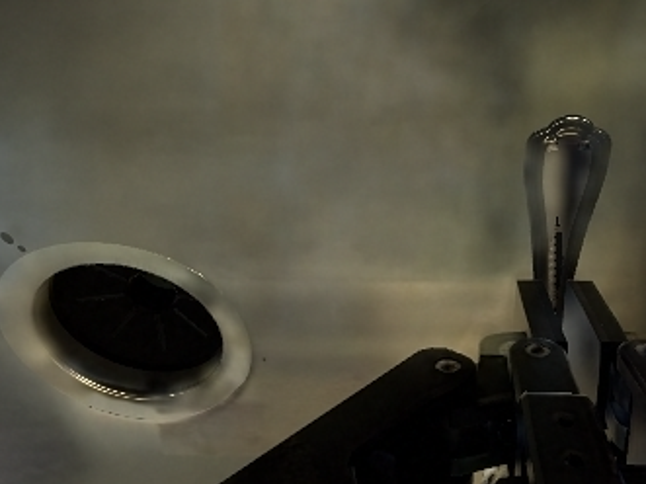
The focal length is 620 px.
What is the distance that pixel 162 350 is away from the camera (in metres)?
0.35

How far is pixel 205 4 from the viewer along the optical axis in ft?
0.66

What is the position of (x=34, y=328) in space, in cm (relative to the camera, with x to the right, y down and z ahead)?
(-13.0, 3.9, 31.4)

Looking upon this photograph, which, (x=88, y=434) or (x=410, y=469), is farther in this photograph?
(x=88, y=434)

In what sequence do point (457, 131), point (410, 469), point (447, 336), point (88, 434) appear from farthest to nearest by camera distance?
point (88, 434) > point (447, 336) > point (457, 131) > point (410, 469)

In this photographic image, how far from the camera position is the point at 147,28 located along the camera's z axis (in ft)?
0.68

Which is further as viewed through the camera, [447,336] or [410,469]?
[447,336]

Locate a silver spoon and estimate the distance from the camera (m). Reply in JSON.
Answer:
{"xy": [570, 170], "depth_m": 0.139}

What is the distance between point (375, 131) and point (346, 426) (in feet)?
0.45

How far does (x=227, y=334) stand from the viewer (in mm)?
297

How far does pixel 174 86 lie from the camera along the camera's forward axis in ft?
0.72

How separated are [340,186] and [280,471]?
0.15 m

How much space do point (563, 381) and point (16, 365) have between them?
0.957ft

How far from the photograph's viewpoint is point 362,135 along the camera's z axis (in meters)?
0.22

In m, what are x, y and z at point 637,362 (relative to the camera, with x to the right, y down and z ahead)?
(0.060, 0.023, 0.112)

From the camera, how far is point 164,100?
224 millimetres

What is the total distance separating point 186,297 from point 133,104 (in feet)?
0.41

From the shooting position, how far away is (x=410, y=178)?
8.98 inches
